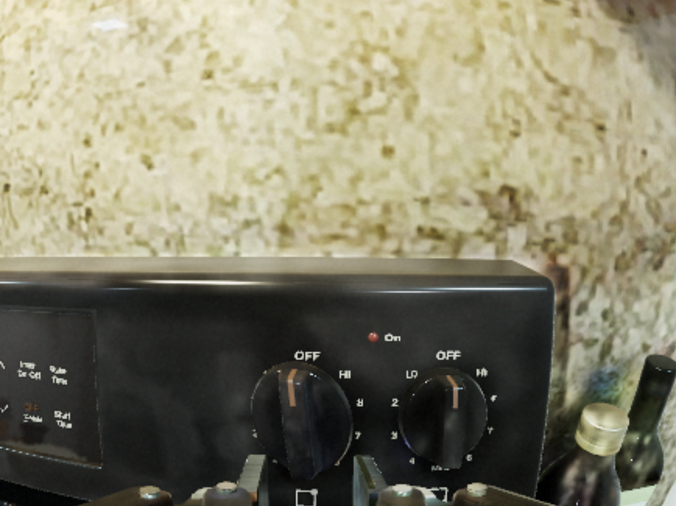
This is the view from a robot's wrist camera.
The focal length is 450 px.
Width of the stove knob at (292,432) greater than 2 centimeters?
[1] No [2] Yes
2
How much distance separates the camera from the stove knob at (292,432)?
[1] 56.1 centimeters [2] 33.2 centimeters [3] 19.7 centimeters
3
